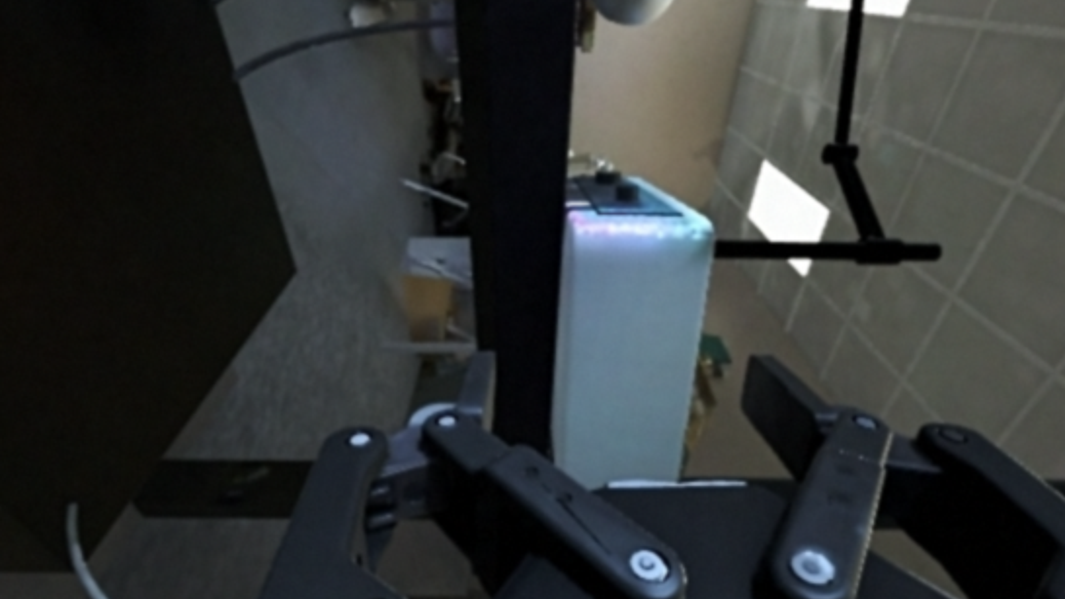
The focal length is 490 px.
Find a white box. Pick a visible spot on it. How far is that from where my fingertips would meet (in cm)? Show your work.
Where the fingertips would meet: pixel (615, 361), depth ≈ 17.4 cm
White box: pixel (656, 328), depth ≈ 15.4 cm
Ahead = object depth - fingertip depth = 15.4 - 17.4 = -2.0 cm
Right of the fingertips ≈ 1.0 cm
Down from the fingertips ≈ -1.2 cm
Distance = √(ahead² + right² + down²) = √((-2.0)² + 1.0² + (-1.2)²) = 2.5 cm
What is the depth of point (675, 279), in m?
0.148
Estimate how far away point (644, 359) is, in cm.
15.8
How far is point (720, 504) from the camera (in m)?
0.094
